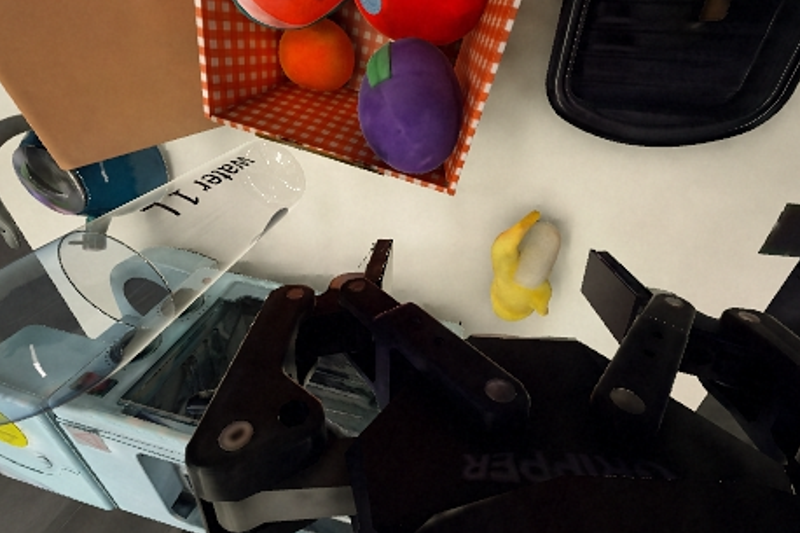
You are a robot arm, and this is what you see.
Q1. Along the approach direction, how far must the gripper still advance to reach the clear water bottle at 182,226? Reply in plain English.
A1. The approach-axis offset between the TCP and the clear water bottle at 182,226 is 4.9 cm.

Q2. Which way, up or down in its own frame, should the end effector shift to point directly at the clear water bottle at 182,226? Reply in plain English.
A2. In the end effector's frame, the vertical direction toward the clear water bottle at 182,226 is down.

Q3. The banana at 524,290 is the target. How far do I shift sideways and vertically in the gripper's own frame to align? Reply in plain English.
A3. To line the gripper up with the banana at 524,290 in its own frame, it should move 6.2 cm right and 10.2 cm down.

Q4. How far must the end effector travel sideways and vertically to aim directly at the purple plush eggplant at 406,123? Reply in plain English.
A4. The alignment correction needed for the purple plush eggplant at 406,123 in the gripper's own frame is 4.1 cm left and 5.4 cm up.

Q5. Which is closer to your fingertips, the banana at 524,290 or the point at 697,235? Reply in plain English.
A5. Between the banana and the point at 697,235, the closer to the fingers is the banana.

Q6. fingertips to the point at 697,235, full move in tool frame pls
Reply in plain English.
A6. In the gripper's own frame, the offset from the fingertips to the point at 697,235 is 21.4 cm right, 5.1 cm down and 14.7 cm forward.

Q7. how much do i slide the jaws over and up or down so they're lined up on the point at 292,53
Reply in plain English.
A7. The sideways and vertical offset from the gripper's axis to the point at 292,53 is 12.8 cm left and 9.5 cm up.

